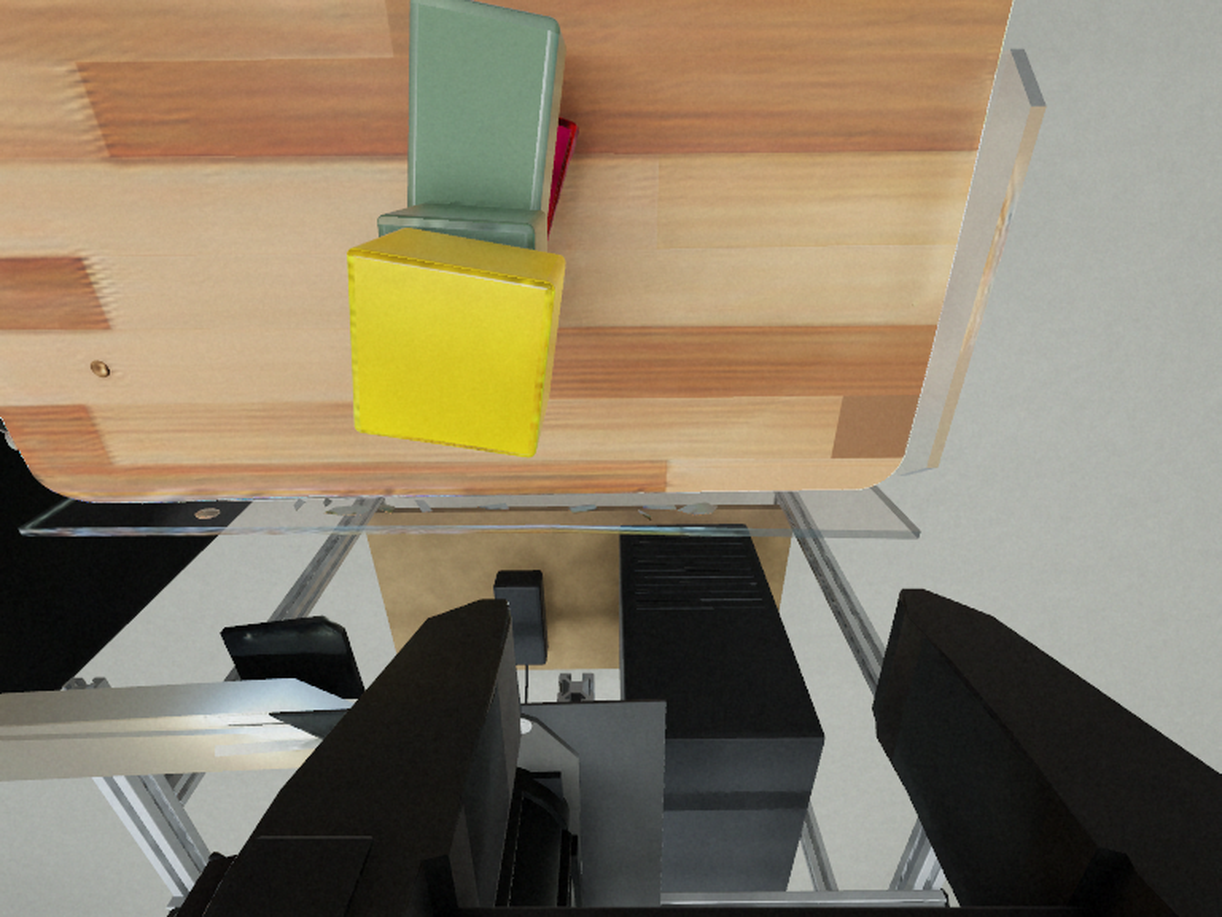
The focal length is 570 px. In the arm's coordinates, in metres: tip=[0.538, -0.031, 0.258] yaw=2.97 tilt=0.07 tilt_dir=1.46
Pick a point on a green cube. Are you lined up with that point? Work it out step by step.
Green cube: pixel (529, 231)
Where the gripper would land: (641, 337)
Gap right in the picture: about -0.028 m
Gap up in the picture: about 0.053 m
Picture right, in the arm's axes = (cos(yaw), sin(yaw)) = (cos(2.97), sin(2.97)) = (-0.985, 0.171)
Picture up, in the arm's axes = (-sin(yaw), cos(yaw)) = (-0.171, -0.985)
Move = gap right * picture right + gap up * picture up = -0.028 * (-0.985, 0.171) + 0.053 * (-0.171, -0.985) = (0.019, -0.057) m
New position = tip + move = (0.538, -0.031) + (0.019, -0.057) = (0.557, -0.088) m
Length of the move = sqrt(0.019^2 + (-0.057)^2) = 0.060 m
Lined up (within 0.02 m)? 0.060 >= 0.02, so no
